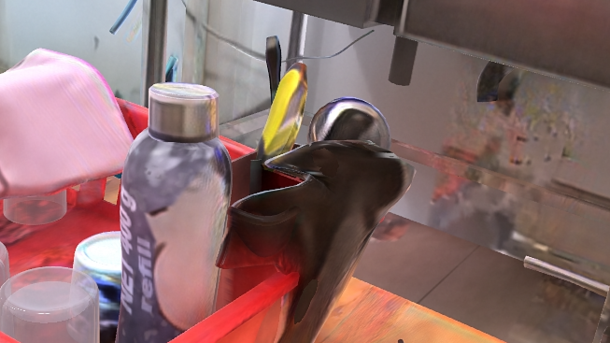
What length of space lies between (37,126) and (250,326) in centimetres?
29.6

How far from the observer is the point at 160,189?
47.3cm

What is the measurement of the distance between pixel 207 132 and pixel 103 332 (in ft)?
0.653

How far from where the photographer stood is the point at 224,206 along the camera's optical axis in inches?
19.31

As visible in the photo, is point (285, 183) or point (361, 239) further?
point (285, 183)

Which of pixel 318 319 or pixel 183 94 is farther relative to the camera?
pixel 318 319

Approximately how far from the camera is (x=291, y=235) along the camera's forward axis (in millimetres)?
517

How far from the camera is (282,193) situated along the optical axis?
0.500 m

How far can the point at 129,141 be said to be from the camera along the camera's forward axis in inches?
29.77

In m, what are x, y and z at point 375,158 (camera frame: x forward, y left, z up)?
(0.506, -0.046, 0.008)

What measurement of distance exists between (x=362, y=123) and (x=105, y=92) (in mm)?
337

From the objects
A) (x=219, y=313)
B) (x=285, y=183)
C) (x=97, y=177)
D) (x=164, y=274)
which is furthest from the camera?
(x=97, y=177)

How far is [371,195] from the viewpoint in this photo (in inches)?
20.31

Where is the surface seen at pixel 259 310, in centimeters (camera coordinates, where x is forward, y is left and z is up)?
(48.4, 2.8, -8.5)

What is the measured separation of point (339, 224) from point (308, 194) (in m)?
0.033

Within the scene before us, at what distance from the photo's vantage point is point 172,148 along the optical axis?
47.5 cm

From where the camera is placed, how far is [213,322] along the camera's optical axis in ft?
1.481
